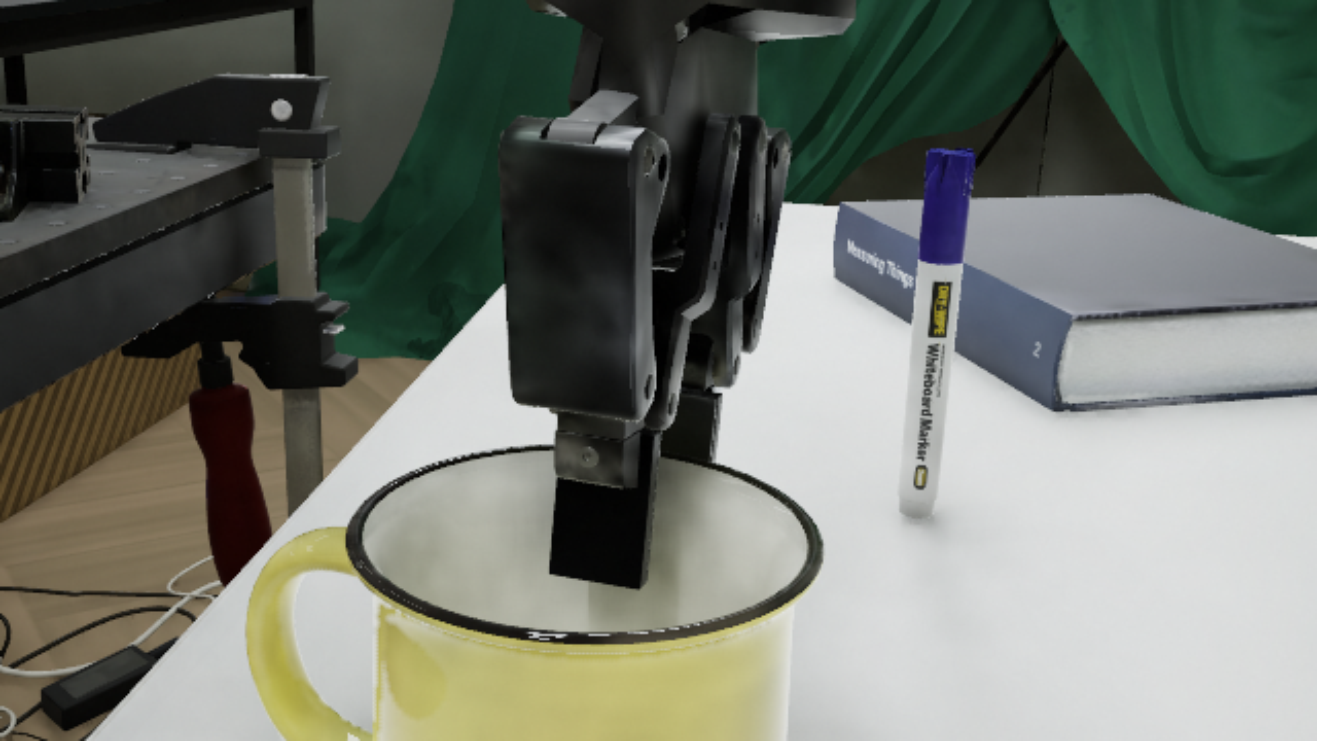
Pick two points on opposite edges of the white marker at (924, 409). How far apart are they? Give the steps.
Real span ≈ 9.2 cm
Edges: (913, 518), (940, 266)
Span in pixels = √((940 - 913)² + (518 - 266)²) = 253 px
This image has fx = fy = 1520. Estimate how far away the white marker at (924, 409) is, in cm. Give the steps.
Depth = focal length × real span / span in pixels = 1520 × 9.2 / 253 = 55.3 cm
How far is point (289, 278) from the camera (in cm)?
66.5
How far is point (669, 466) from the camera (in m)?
0.350
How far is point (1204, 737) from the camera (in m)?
0.410
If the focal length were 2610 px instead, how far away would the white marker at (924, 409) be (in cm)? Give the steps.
Depth = focal length × real span / span in pixels = 2610 × 9.2 / 253 = 94.9 cm
